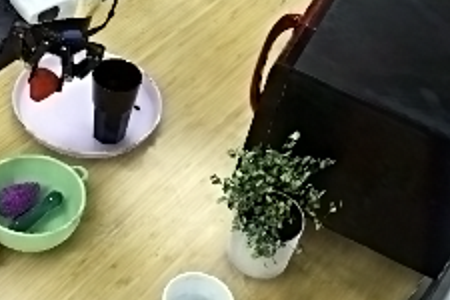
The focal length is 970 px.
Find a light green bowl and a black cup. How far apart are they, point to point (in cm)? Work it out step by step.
Light green bowl: pixel (39, 173), depth ≈ 146.5 cm
Black cup: pixel (109, 111), depth ≈ 149.1 cm
Gap in the image plane ≈ 14.0 cm
Depth gap = 149.1 - 146.5 = 2.6 cm
Total distance = √(gap in the image plane² + depth gap²) = √(14.0² + 2.6²) = 14.2 cm
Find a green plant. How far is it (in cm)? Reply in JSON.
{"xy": [275, 231], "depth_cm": 131.5}
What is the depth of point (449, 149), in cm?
128.5
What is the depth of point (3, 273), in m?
1.353
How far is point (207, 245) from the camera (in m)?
1.447
